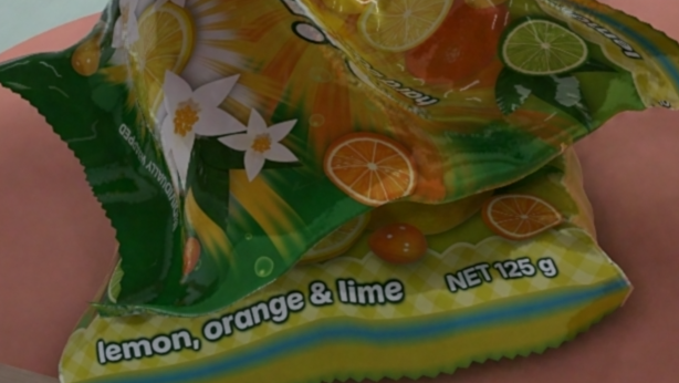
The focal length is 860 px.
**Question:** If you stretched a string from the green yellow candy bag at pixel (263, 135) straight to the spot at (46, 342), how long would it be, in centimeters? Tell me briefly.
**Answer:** It's about 10.8 cm.

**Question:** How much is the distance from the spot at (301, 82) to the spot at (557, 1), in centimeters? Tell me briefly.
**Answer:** About 7.9 cm, straight-line.

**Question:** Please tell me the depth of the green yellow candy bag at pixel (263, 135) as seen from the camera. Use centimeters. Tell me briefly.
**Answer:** Its depth is about 17.0 cm.

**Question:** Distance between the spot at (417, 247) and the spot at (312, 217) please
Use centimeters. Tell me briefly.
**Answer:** Close to 4.7 cm.

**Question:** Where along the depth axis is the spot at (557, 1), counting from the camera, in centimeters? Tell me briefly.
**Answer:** 21.9 cm.

